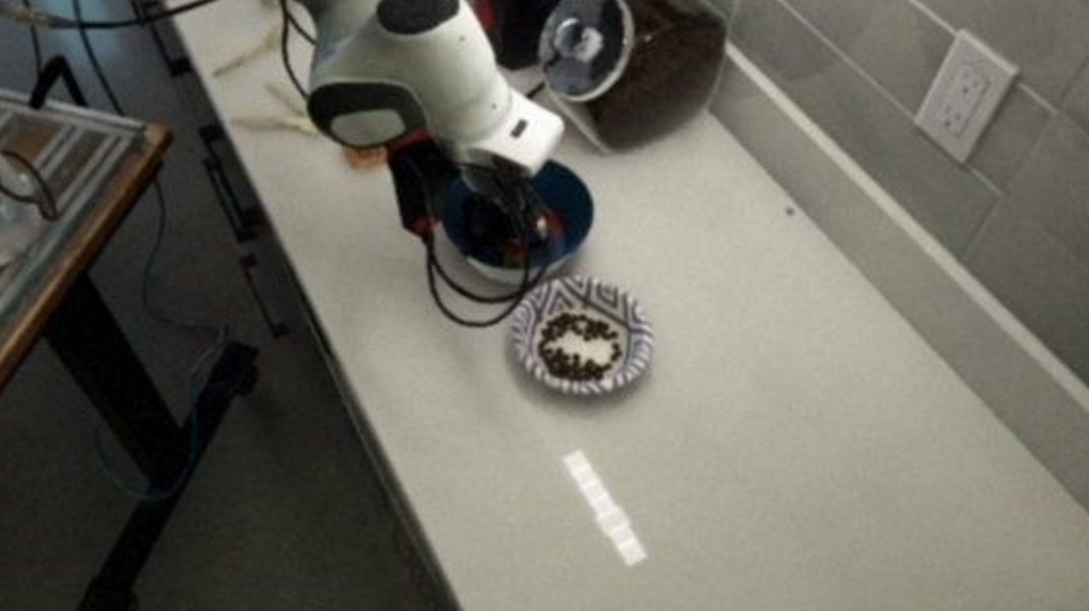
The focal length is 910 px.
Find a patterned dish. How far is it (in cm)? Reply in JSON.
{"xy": [554, 299], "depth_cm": 102.3}
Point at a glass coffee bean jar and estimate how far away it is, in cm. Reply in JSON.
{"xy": [672, 75], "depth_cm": 108.0}
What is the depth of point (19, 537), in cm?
183.4
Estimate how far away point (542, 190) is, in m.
1.107
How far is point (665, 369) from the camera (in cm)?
99.3
